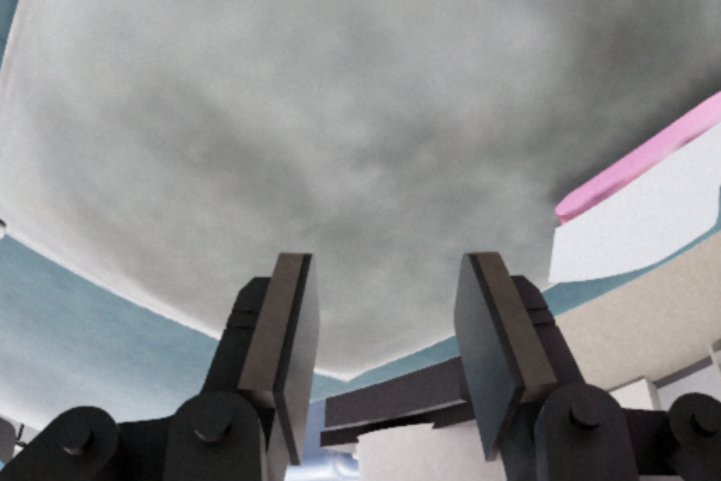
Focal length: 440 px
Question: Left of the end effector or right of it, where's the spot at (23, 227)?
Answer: The answer is left.

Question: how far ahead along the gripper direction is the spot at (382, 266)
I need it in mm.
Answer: Approximately 31 mm.

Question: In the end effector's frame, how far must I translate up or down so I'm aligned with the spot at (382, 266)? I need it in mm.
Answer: The gripper should go 13 mm down.

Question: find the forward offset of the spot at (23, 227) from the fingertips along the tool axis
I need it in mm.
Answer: About 37 mm.

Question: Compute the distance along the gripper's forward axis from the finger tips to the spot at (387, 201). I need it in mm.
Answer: 22 mm.

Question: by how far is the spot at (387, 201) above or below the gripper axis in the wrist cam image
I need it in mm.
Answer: A correction of 12 mm up.

